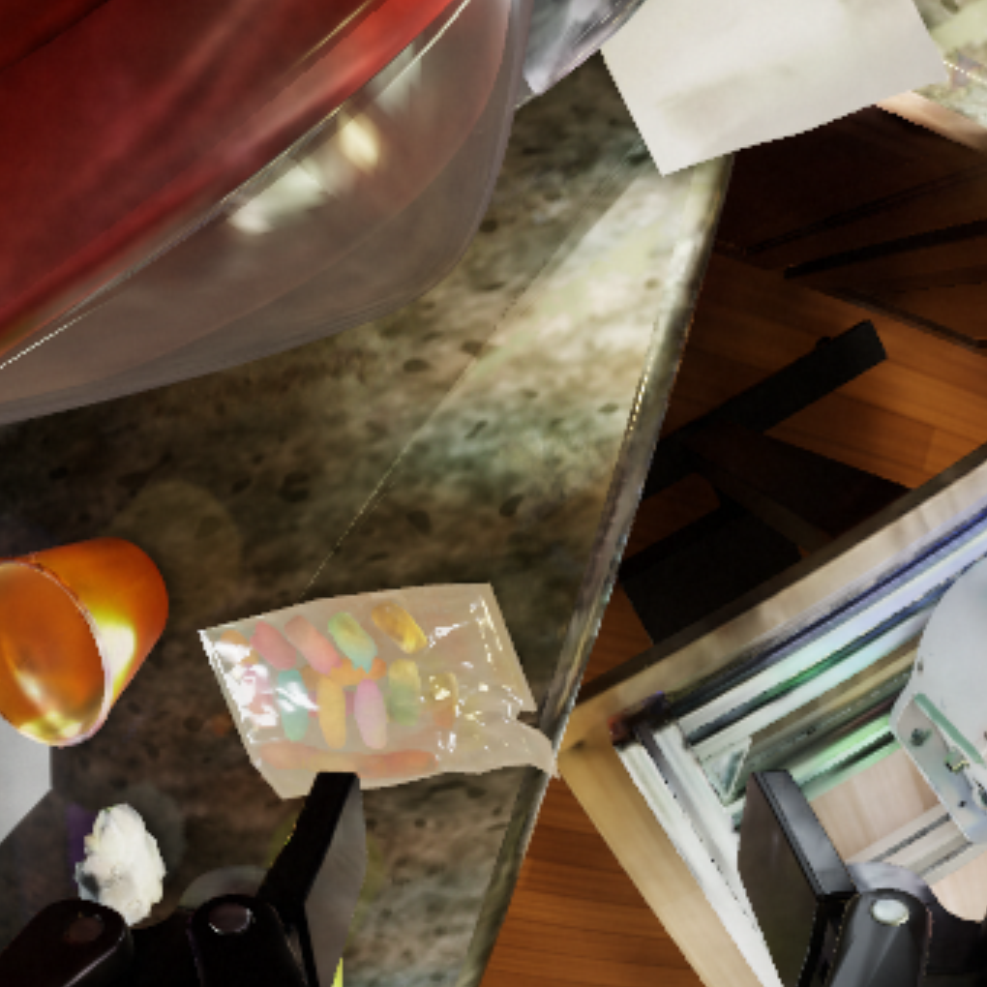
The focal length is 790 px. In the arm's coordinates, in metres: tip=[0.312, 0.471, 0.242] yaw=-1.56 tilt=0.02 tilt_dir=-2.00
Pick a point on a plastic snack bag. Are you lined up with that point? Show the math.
Plastic snack bag: at (463, 672)
Spot straight below the gripper: (526, 525)
Offset right in the picture ≈ -0.028 m
Offset up in the picture ≈ -0.064 m
Picture right, in the arm's axes = (cos(yaw), sin(yaw)) = (cos(-1.56), sin(-1.56)) = (0.011, -1.000)
Picture up, in the arm's axes = (-sin(yaw), cos(yaw)) = (1.000, 0.011)
Move = offset right · picture right + offset up · picture up = -0.028 · (0.011, -1.000) + (-0.064) · (1.000, 0.011) = (-0.064, 0.027) m
Target = tip + move = (0.312, 0.471) + (-0.064, 0.027) = (0.248, 0.498) m
Length of the move = √((-0.064)² + 0.027²) = 0.069 m
Lined up (within 0.02 m)? 0.069 ≥ 0.02, so no
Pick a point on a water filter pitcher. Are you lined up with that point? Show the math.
Water filter pitcher: at (303, 268)
Spot straight below the gripper: (526, 525)
Offset right in the picture ≈ -0.044 m
Offset up in the picture ≈ 0.094 m
Picture right, in the arm's axes = (cos(yaw), sin(yaw)) = (cos(-1.56), sin(-1.56)) = (0.011, -1.000)
Picture up, in the arm's axes = (-sin(yaw), cos(yaw)) = (1.000, 0.011)
Move = offset right · picture right + offset up · picture up = -0.044 · (0.011, -1.000) + 0.094 · (1.000, 0.011) = (0.094, 0.045) m
Target = tip + move = (0.312, 0.471) + (0.094, 0.045) = (0.406, 0.516) m
Length of the move = √(0.094² + 0.045²) = 0.104 m
Lined up (within 0.02 m)? 0.104 ≥ 0.02, so no
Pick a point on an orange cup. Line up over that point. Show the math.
Orange cup: at (21, 611)
Spot straight below the gripper: (526, 525)
Offset right in the picture ≈ -0.231 m
Offset up in the picture ≈ -0.032 m
Picture right, in the arm's axes = (cos(yaw), sin(yaw)) = (cos(-1.56), sin(-1.56)) = (0.011, -1.000)
Picture up, in the arm's axes = (-sin(yaw), cos(yaw)) = (1.000, 0.011)
Move = offset right · picture right + offset up · picture up = -0.231 · (0.011, -1.000) + (-0.032) · (1.000, 0.011) = (-0.035, 0.231) m
Target = tip + move = (0.312, 0.471) + (-0.035, 0.231) = (0.277, 0.702) m
Length of the move = √((-0.035)² + 0.231²) = 0.234 m
Already lined up (within 0.02 m)? 0.234 ≥ 0.02, so no
